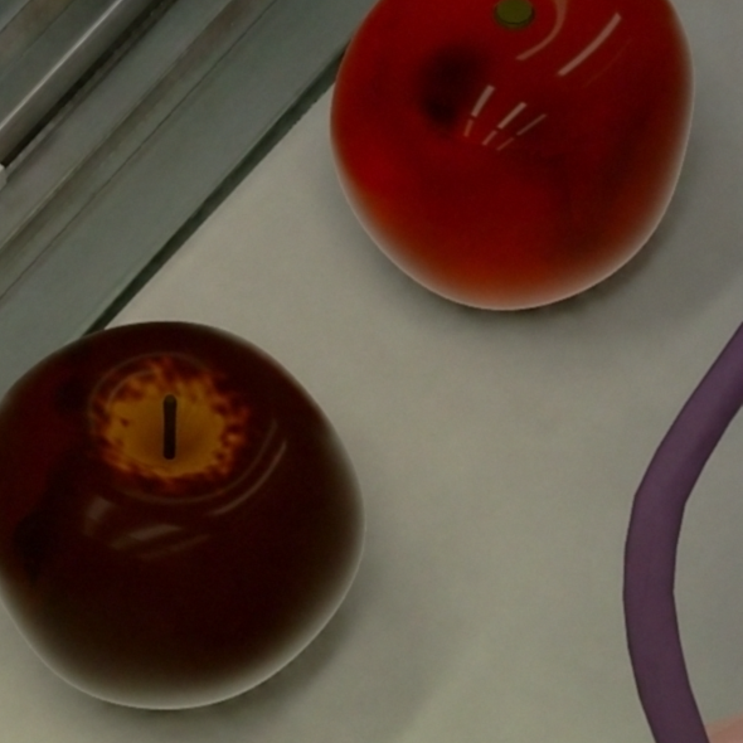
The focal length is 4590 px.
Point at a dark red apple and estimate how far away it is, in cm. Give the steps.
Position in the image: (111, 506)
Edges: (56, 349), (273, 674)
Apparent size = sqrt((273 - 56)^2 + (674 - 349)^2) = 391 px
Physical size: about 7.9 cm
Depth = focal length * physical size / apparent size = 4590 * 7.9 / 391 = 92.7 cm
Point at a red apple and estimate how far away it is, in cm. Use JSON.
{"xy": [532, 77], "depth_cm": 96.4}
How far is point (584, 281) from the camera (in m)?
0.995
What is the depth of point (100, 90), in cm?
108.2
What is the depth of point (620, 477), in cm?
99.8
